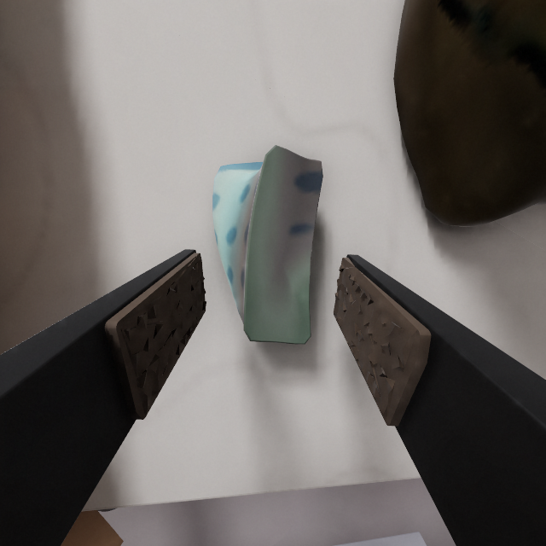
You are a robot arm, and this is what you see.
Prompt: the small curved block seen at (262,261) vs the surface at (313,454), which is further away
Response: Of the small curved block seen at (262,261) and the surface at (313,454), the one sitting further away is the surface at (313,454).

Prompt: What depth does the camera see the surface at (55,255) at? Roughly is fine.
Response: The z-distance from the camera to the surface at (55,255) is 0.12 m.

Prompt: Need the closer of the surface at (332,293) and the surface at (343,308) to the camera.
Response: In the comparison between the surface at (332,293) and the surface at (343,308), the closer to the camera is the surface at (343,308).

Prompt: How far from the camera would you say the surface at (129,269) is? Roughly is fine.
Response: The image puts the surface at (129,269) at a depth of 0.12 m.

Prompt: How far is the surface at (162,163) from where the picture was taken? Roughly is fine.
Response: From the lens, the surface at (162,163) is about 0.12 m away.

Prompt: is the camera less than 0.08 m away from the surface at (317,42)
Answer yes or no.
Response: No

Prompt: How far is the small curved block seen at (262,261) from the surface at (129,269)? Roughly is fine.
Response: As the crow flies, the small curved block seen at (262,261) to the surface at (129,269) is 0.08 m.

